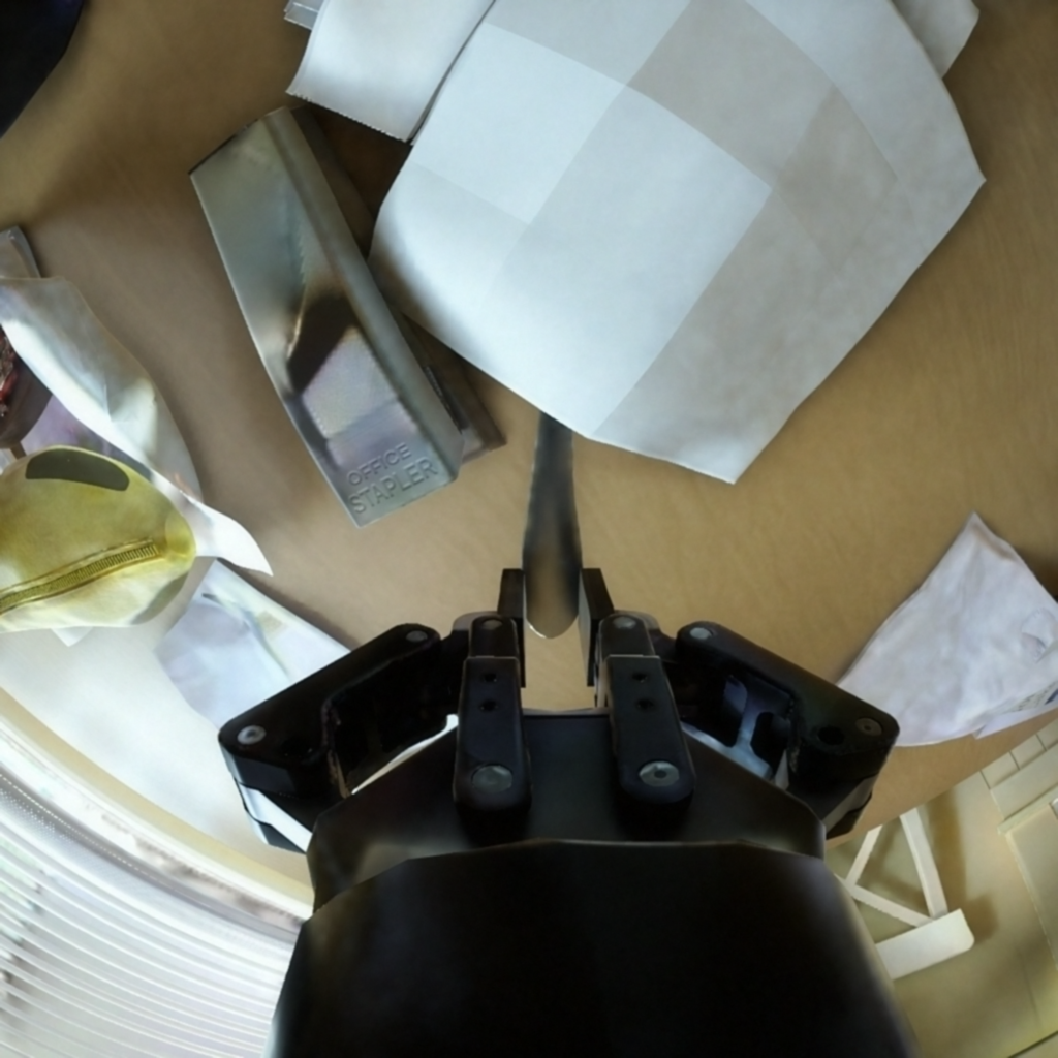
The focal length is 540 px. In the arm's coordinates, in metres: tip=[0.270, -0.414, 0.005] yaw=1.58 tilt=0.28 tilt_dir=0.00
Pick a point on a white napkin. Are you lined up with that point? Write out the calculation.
White napkin: at (978, 666)
Going straight down, the gripper lands at: (547, 521)
Error right in the image ≈ 0.283 m
Error up in the image ≈ -0.099 m
Image right, in the arm's axes = (cos(yaw), sin(yaw)) = (cos(1.58), sin(1.58)) = (-0.009, 1.000)
Image up, in the arm's axes = (-sin(yaw), cos(yaw)) = (-1.000, -0.009)
Move = error right * image right + error up * image up = 0.283 * (-0.009, 1.000) + (-0.099) * (-1.000, -0.009) = (0.096, 0.284) m
New position = tip + move = (0.270, -0.414) + (0.096, 0.284) = (0.366, -0.130) m
Distance to move = sqrt(0.096^2 + 0.284^2) = 0.300 m
Lined up (within 0.02 m)? 0.300 >= 0.02, so no
